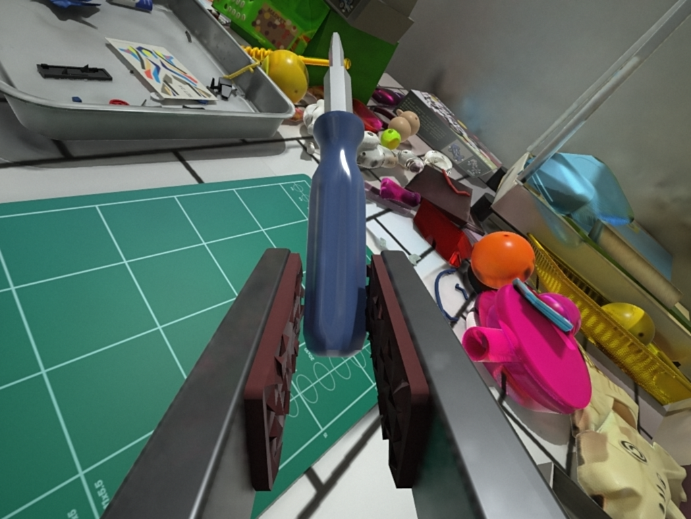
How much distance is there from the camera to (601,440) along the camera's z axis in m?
0.244

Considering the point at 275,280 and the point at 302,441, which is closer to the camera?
the point at 275,280

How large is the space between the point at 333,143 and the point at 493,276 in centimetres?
29.3

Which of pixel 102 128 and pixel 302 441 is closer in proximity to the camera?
pixel 302 441

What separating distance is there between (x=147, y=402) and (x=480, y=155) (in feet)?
1.991

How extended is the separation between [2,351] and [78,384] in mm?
36

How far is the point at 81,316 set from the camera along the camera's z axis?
168mm

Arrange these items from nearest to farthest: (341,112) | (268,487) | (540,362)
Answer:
(268,487) < (341,112) < (540,362)

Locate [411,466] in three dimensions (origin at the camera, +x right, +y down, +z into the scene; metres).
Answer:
(0.008, 0.025, 0.038)

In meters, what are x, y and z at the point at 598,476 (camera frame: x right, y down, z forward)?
(0.178, 0.153, 0.223)

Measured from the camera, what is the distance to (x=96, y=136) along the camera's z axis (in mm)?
239

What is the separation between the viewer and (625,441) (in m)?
0.244

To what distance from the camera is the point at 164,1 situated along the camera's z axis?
1.442 ft

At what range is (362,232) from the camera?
0.251 ft

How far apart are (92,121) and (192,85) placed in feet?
0.498

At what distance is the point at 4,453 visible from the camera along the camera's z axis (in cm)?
12.7

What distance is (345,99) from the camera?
0.284ft
